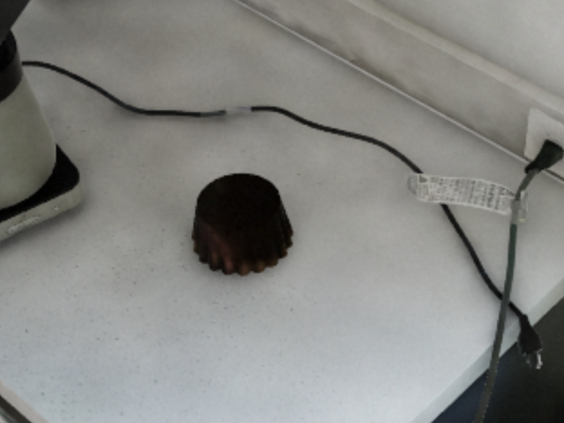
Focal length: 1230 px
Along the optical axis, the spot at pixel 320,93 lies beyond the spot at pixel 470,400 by 0.23 metres.
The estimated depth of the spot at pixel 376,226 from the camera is 1.44 metres.
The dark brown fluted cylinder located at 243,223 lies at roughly 1.37 metres from the camera.
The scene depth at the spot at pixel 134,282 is 1.40 metres.
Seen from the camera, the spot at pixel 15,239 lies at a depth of 1.46 metres.
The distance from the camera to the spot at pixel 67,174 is 1.48 metres.
